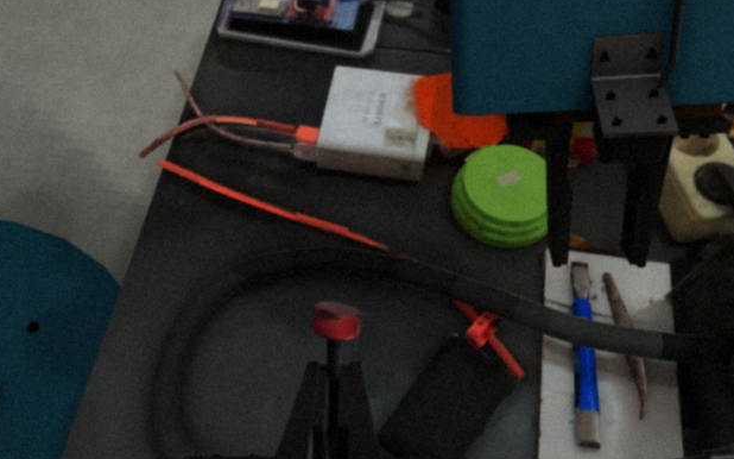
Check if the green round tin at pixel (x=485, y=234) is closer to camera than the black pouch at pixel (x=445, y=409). no
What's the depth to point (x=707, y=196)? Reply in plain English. Point (x=707, y=196) has a depth from the camera of 44.8cm.
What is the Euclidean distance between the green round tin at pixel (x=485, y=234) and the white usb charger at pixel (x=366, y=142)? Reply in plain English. The green round tin at pixel (x=485, y=234) and the white usb charger at pixel (x=366, y=142) sit about 11.6cm from each other.
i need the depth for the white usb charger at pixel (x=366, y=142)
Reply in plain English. The distance between the lens and the white usb charger at pixel (x=366, y=142) is 47.7cm.
